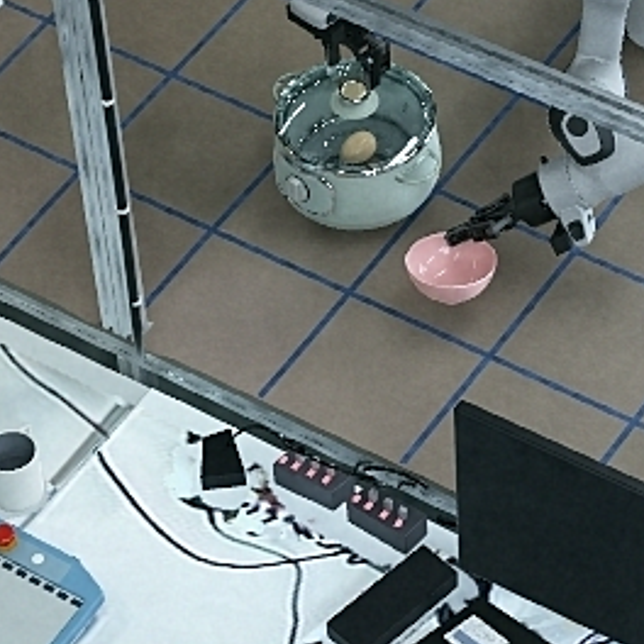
Question: Please give distance of the spot at <330, 335> from the spot at <435, 198>. (Unit: m) Digits only.
Answer: 0.31

Question: What's the z-distance of the teach pendant at <8, 603> from the camera in m? Digits only.
Answer: 4.62

Question: Can you tell if the pink bowl at <425, 262> is more than 3 m away from the camera? Yes or no?
Answer: yes

Question: Where along the depth axis is the spot at <330, 335>, counting from the camera in m? Digits only.
Answer: 4.87

Question: If I drew a straight line from the pink bowl at <425, 262> to the clear glass lid at <328, 101>, how long would it be in m? Digits only.
Answer: 0.29

Question: Tell me how far into the scene the clear glass lid at <328, 101> sits, measured from the camera. (Unit: m) Digits only.
Answer: 4.95

Question: dist the spot at <225, 306> to the teach pendant at <8, 603> in m? Digits only.
Answer: 0.58

Question: So how far is the spot at <6, 18> from the spot at <440, 411> in m? Digits only.
Answer: 1.08

